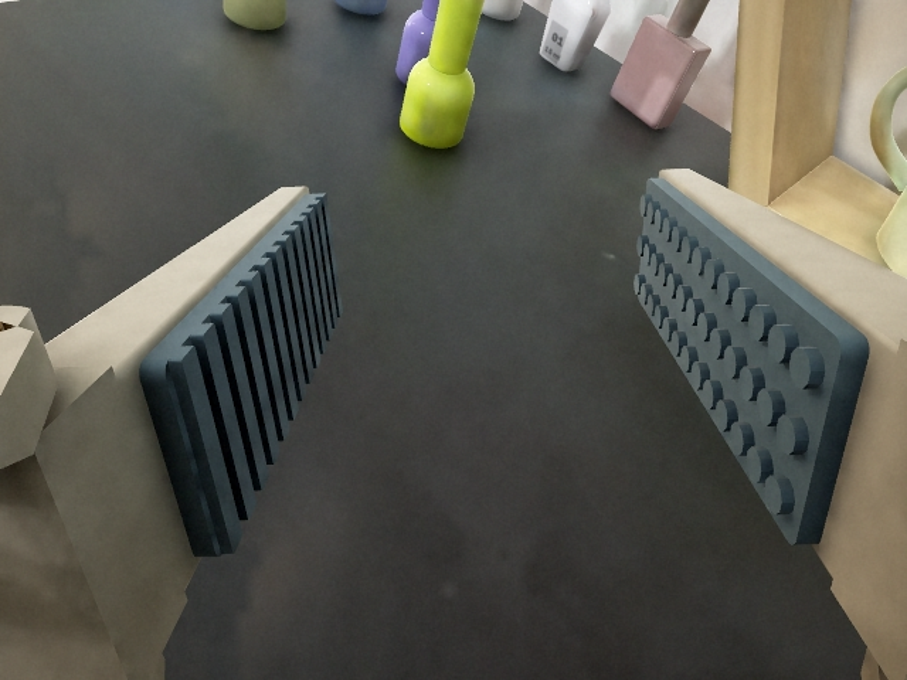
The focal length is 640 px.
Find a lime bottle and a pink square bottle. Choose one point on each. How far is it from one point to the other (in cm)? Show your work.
Lime bottle: pixel (445, 104), depth ~ 27.2 cm
Pink square bottle: pixel (679, 60), depth ~ 32.7 cm
Difference in the image plane ~ 12.6 cm
Depth difference = 32.7 - 27.2 = 5.5 cm
Straight-line distance = sqrt(difference in the image plane**2 + depth difference**2) = sqrt(12.6**2 + 5.5**2) = 13.7 cm
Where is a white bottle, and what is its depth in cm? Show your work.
Pixel: (580, 24)
Opposite edges: (545, 25), (596, 38)
Apparent span = sqrt((596 - 545)**2 + (38 - 25)**2) = 53 px
True span ~ 3.0 cm
Depth = focal length * true span / apparent span = 640 * 3.0 / 53 = 36.2 cm
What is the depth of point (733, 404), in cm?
6.3
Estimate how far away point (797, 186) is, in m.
0.316
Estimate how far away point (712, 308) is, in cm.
6.9
